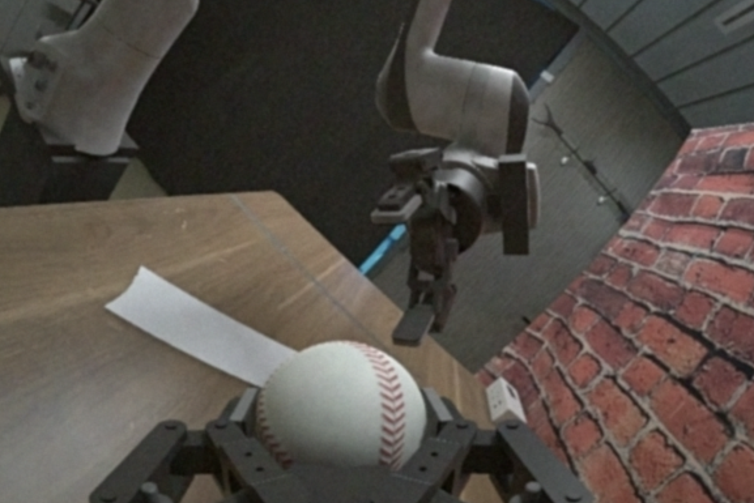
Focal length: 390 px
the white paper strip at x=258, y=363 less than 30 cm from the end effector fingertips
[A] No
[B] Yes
[B] Yes
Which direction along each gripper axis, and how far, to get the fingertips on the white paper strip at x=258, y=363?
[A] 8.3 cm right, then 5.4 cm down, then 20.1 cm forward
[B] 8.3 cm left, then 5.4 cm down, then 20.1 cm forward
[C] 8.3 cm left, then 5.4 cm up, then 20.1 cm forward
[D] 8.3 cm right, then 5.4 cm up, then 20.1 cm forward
[B] 8.3 cm left, then 5.4 cm down, then 20.1 cm forward
